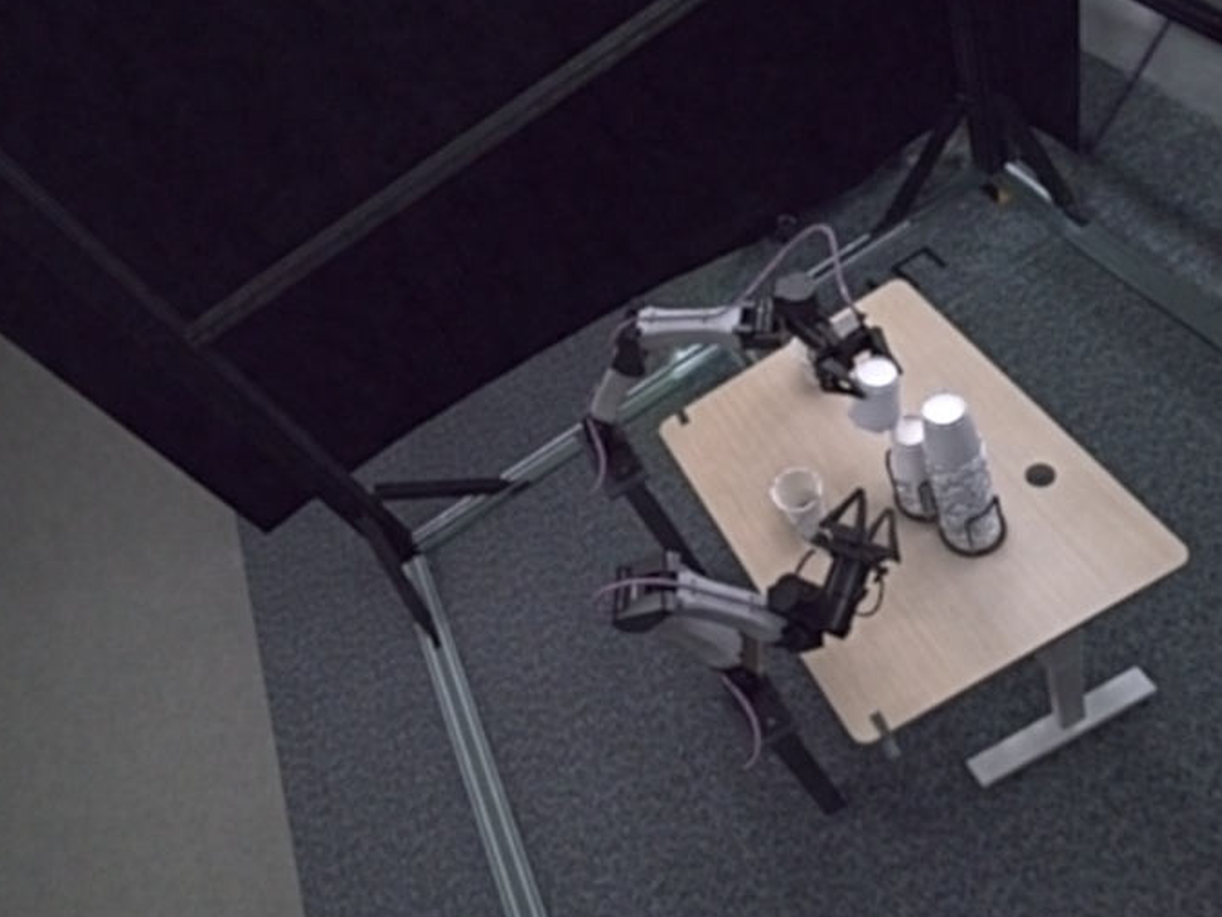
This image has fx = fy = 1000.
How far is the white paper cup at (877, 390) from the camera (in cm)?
164.9
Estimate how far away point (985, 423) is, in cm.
185.8
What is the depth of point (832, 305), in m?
3.081
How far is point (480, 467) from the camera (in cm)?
333.5
